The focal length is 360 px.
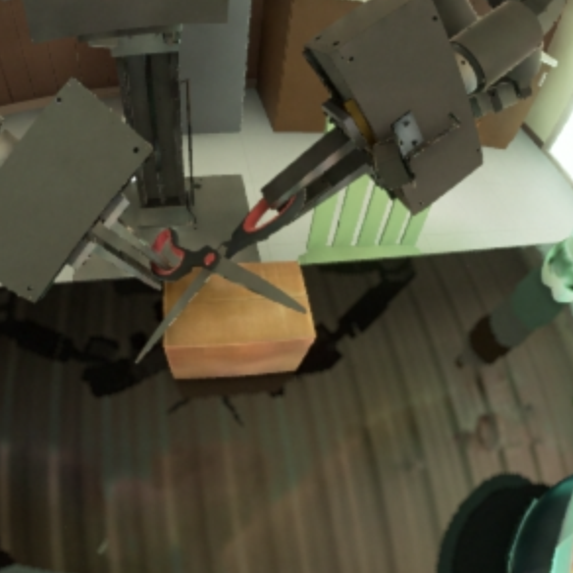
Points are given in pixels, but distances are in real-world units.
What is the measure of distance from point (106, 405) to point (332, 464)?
0.25m

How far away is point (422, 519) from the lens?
324mm

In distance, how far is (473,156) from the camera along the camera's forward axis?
25.5 centimetres

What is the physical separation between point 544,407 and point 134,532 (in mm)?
552

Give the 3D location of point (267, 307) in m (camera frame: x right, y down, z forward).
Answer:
(-0.017, 0.019, 0.326)

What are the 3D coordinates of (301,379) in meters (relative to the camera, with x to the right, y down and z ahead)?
(0.018, 0.104, 0.391)

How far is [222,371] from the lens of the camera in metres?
0.36

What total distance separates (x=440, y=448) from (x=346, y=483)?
125mm

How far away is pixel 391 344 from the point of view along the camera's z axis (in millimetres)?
435

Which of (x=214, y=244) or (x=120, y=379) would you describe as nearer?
(x=120, y=379)

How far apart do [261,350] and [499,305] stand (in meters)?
0.41

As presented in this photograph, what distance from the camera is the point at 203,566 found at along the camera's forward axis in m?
0.27

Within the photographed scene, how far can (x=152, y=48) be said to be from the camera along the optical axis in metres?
0.56

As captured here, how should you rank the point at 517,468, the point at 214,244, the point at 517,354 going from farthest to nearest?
1. the point at 214,244
2. the point at 517,354
3. the point at 517,468

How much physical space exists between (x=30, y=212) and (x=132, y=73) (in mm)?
646

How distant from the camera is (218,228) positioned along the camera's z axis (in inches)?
41.31

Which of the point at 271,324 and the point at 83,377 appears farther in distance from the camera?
the point at 83,377

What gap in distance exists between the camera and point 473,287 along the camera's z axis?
512 mm

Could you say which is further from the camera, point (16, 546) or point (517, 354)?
point (517, 354)

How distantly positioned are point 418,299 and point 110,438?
1.386 ft

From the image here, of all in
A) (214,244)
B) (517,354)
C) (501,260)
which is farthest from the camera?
(214,244)

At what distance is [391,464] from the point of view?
1.163 feet

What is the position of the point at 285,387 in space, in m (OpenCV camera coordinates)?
(0.001, 0.111, 0.383)
